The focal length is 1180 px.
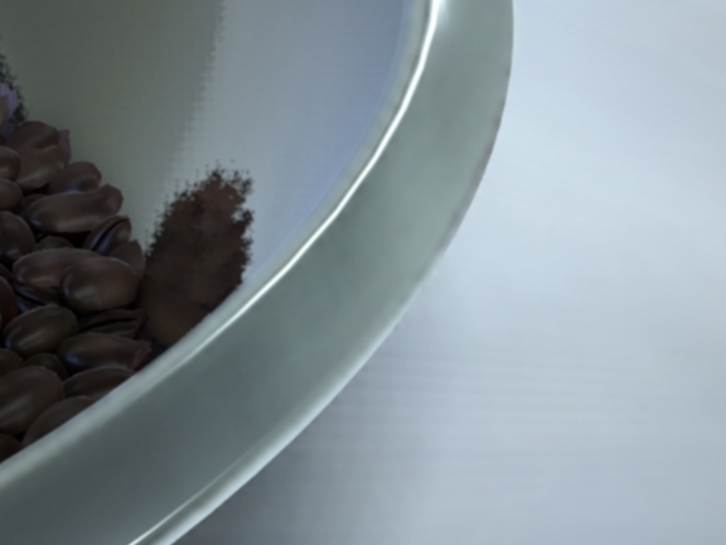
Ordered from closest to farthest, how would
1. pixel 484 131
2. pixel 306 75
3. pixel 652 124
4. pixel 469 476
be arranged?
pixel 484 131
pixel 306 75
pixel 469 476
pixel 652 124

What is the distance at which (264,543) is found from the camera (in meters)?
0.157

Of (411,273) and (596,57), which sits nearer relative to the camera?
(411,273)

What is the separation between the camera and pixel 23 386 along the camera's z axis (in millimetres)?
145

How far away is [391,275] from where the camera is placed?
3.40 inches

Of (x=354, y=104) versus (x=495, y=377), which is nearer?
(x=354, y=104)

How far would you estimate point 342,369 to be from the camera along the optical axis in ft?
0.262

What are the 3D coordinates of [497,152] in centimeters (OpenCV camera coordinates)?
(2.5, -2.3, 22.2)

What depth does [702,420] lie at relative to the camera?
18.2 cm

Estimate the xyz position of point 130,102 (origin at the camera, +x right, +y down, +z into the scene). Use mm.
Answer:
(-36, -26, 182)

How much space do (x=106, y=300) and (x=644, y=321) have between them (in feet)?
0.290

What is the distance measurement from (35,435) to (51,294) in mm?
29

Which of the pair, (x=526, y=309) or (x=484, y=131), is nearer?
(x=484, y=131)

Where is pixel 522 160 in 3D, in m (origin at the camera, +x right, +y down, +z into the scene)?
(0.030, -0.021, 0.221)

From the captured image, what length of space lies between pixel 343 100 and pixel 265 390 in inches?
2.13

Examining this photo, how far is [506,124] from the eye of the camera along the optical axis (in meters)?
0.229

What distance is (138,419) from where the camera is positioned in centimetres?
7.3

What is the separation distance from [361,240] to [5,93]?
0.124 meters

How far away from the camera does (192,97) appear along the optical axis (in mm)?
172

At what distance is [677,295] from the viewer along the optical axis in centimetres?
20.1

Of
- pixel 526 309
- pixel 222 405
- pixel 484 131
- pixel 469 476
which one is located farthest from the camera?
pixel 526 309

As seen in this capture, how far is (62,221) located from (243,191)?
3.8 centimetres

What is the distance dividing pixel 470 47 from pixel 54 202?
0.091m
